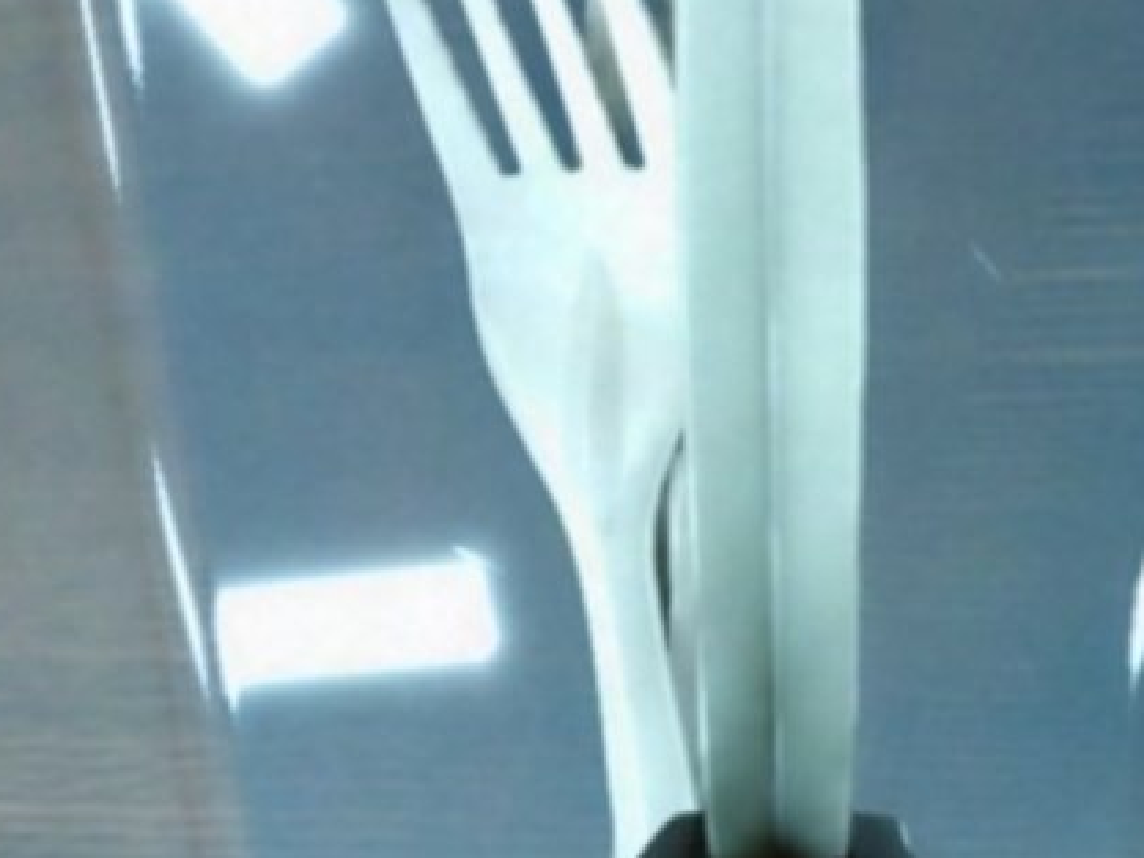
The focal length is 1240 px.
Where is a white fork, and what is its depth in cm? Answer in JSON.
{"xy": [764, 810], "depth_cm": 8.3}
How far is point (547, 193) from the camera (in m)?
0.120
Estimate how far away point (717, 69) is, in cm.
6.7
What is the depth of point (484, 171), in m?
0.118
